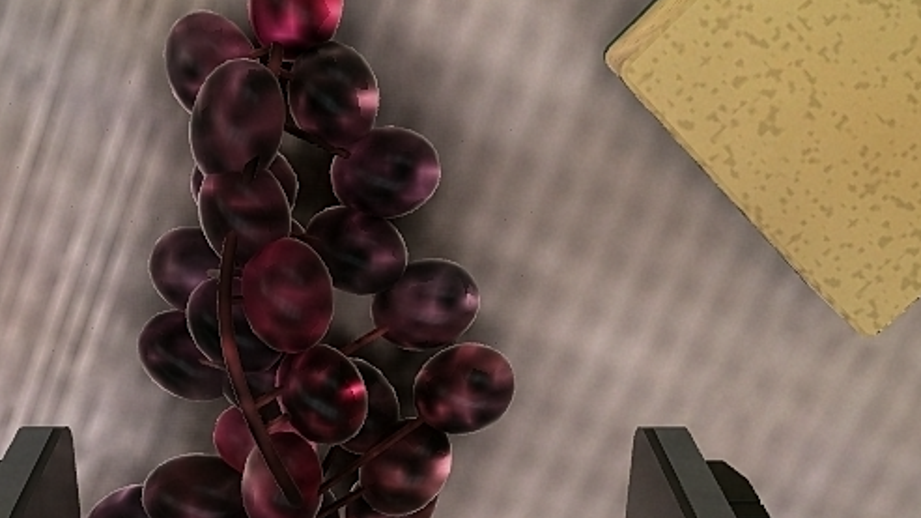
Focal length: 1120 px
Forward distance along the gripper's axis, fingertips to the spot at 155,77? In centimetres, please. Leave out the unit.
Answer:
6
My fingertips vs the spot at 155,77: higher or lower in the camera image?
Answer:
lower
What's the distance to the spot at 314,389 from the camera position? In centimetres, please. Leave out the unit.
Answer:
19
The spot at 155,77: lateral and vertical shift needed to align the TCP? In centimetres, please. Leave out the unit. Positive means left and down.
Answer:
4, -5
